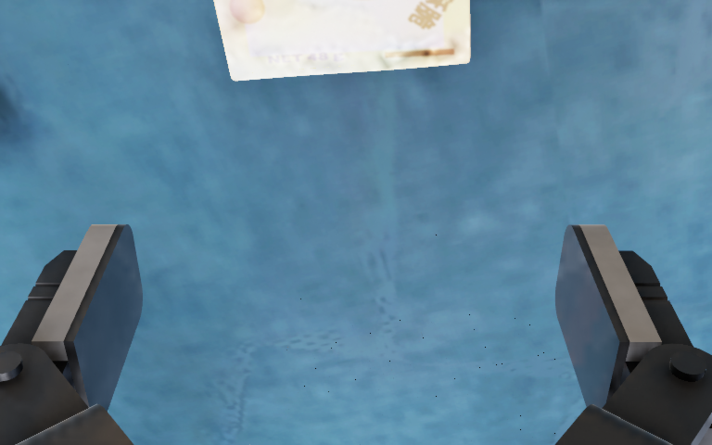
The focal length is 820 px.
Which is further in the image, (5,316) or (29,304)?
(5,316)

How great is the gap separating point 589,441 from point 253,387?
0.310 m

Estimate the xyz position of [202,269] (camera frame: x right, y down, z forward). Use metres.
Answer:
(-0.065, 0.020, 0.345)

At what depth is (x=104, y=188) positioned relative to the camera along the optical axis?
1.036 feet

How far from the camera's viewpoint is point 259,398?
404 millimetres

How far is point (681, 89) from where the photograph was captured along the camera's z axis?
0.963ft

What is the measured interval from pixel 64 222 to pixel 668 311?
0.252 metres

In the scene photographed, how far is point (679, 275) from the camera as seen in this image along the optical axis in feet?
1.167

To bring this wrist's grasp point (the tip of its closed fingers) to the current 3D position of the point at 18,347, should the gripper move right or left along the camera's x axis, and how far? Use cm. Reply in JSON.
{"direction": "left", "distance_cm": 5.0}

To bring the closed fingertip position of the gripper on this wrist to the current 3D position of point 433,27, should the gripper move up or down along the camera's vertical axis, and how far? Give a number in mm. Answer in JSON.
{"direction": "up", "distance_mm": 60}

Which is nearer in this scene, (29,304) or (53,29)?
(29,304)

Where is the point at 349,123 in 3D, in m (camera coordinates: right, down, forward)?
(-0.002, -0.036, 0.299)

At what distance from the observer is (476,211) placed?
0.329 m

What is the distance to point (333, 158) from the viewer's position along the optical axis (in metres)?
0.309

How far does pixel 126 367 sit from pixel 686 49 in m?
0.276

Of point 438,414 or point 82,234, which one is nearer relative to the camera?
point 82,234

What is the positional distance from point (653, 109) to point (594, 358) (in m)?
0.183

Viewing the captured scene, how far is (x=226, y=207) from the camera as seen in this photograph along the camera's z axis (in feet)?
1.061

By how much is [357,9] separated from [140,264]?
6.48 inches

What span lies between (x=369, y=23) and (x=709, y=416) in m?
0.151

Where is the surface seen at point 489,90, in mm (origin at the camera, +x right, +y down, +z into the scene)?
(48, -47, 292)

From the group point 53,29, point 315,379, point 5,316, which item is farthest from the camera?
point 315,379

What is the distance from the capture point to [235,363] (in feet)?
1.267

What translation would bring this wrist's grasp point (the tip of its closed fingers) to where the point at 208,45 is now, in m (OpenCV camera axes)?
(-0.049, -0.065, 0.107)

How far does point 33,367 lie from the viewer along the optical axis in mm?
122

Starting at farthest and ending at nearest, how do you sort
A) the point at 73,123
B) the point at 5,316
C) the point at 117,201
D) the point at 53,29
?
the point at 5,316 > the point at 117,201 > the point at 73,123 > the point at 53,29

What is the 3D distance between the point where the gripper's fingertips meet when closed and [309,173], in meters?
0.146
